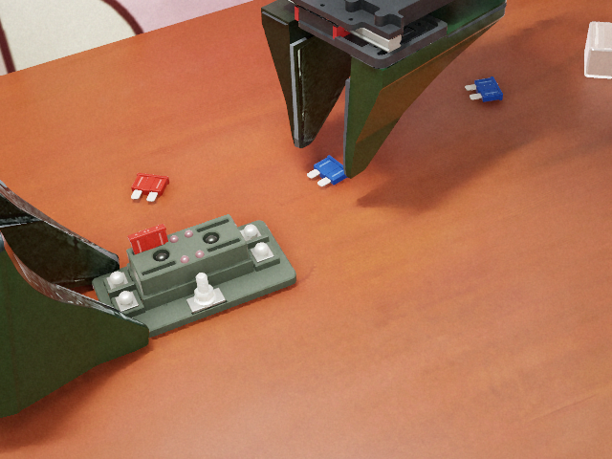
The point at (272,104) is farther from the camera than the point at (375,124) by 107 millimeters.
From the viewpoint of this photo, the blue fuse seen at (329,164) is 593 millimeters away.
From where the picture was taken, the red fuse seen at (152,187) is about 588 millimeters away.
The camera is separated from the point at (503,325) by 506 millimeters.
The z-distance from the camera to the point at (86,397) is 489 millimeters.
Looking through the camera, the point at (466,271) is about 534 millimeters away.
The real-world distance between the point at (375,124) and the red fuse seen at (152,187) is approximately 138 millimeters.
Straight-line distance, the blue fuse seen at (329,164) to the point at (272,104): 74 millimeters.
